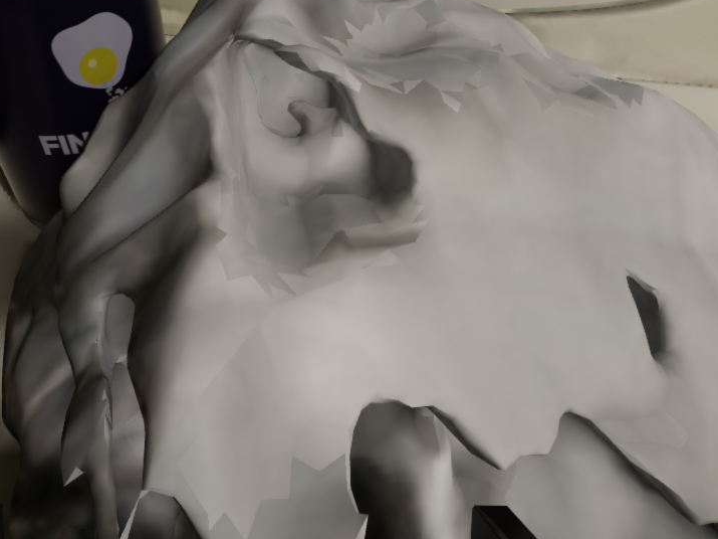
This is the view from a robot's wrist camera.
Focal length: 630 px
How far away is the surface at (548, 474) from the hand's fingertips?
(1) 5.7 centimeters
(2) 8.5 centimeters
(2)

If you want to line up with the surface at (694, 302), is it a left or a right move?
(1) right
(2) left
(1)

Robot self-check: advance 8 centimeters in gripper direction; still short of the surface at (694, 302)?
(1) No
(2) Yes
(1)

